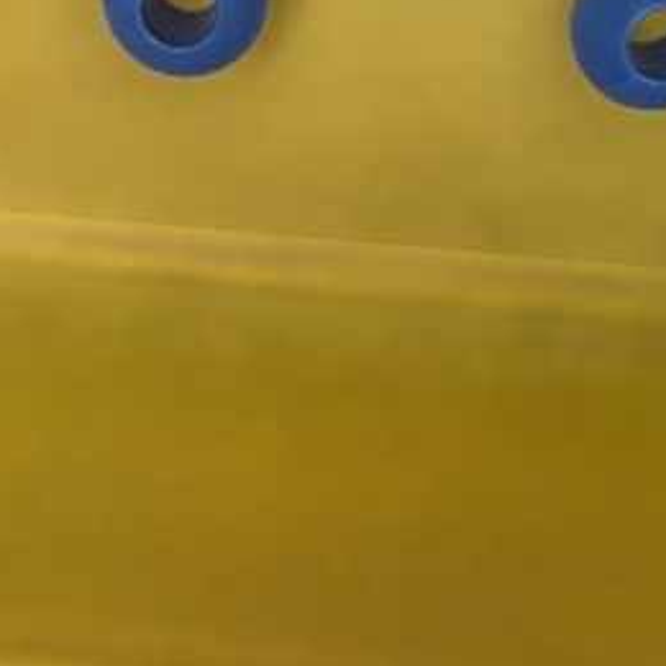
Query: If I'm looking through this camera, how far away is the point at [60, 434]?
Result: Roughly 7.3 in.
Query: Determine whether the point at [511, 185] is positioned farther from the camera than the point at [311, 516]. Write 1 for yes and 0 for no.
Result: 1
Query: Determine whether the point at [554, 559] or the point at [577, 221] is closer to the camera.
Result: Looks like the point at [554, 559].
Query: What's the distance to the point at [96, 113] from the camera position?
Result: The camera is 7.9 in from the point at [96, 113].
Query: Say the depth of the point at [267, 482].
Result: The point at [267, 482] sits about 7.1 in away.
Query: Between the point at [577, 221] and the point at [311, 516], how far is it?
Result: About 2.2 in, straight-line.
